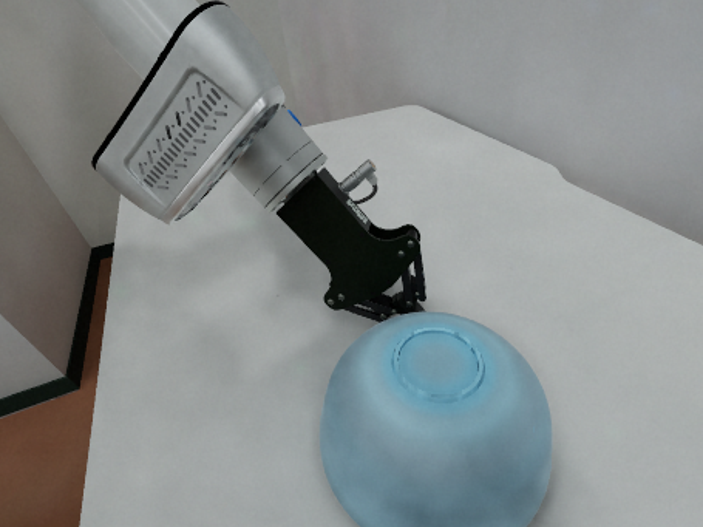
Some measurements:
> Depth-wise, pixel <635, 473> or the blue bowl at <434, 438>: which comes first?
blue bowl at <434, 438>
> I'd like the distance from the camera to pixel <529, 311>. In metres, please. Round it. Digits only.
0.31
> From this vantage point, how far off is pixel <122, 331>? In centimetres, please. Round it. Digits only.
34
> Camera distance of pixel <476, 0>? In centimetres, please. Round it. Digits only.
60
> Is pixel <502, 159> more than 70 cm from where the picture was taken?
no
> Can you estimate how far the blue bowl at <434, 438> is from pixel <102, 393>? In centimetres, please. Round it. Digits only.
27
